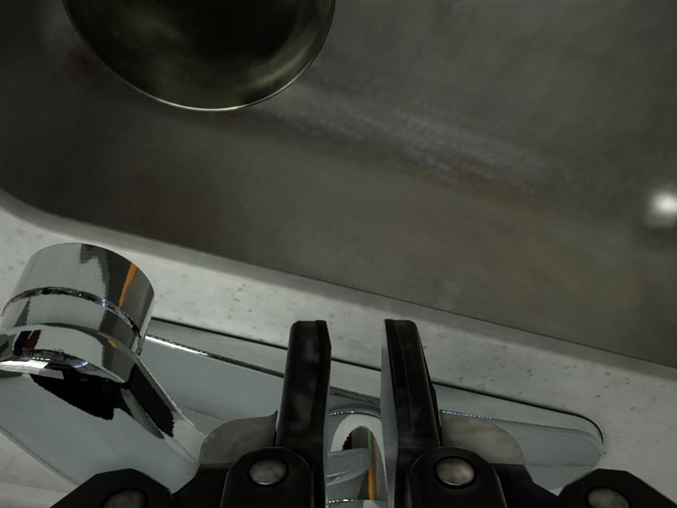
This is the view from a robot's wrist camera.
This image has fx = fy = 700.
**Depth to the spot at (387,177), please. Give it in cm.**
The spot at (387,177) sits about 39.5 centimetres away.

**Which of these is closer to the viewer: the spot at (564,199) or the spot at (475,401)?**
The spot at (475,401) is nearer the lens.

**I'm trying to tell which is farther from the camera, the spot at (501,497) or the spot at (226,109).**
It would be the spot at (226,109).

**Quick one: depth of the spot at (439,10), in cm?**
36.6 centimetres.

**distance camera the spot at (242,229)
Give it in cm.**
About 32.2 centimetres from the camera.

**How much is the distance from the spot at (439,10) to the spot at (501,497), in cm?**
The distance is about 32.0 centimetres.

